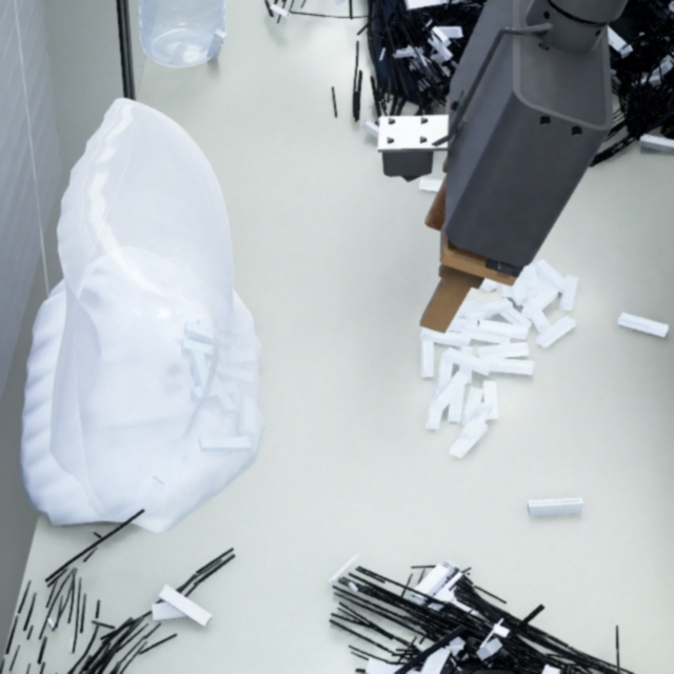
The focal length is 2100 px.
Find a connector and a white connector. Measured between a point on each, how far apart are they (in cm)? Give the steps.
Connector: at (177, 601), depth: about 113.1 cm
White connector: at (568, 503), depth: about 119.3 cm
Offset in the image plane: about 22.3 cm
Depth offset = 119.3 - 113.1 = 6.2 cm
Distance = sqrt(offset in the image plane^2 + depth offset^2) = sqrt(22.3^2 + 6.2^2) = 23.1 cm
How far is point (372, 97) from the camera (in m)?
1.531
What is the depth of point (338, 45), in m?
1.585
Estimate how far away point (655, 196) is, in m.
1.435
